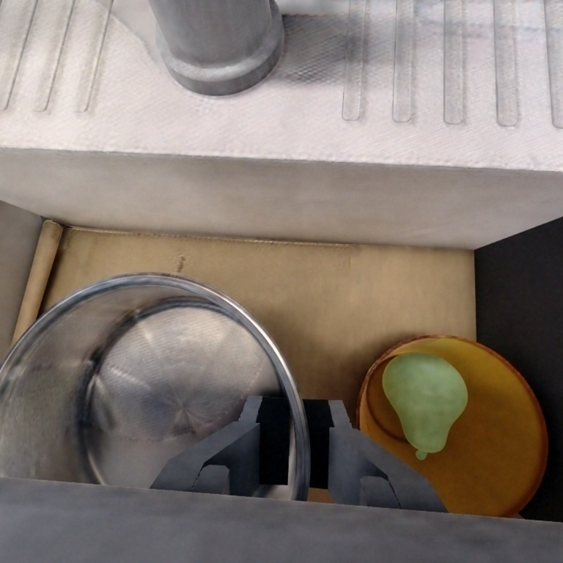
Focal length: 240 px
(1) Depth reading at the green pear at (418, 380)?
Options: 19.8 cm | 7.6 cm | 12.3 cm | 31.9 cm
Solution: 12.3 cm
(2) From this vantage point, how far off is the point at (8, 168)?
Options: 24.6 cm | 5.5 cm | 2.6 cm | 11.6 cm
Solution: 11.6 cm
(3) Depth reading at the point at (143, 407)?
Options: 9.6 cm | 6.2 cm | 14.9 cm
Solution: 9.6 cm
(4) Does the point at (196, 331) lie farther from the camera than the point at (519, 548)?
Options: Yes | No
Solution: Yes
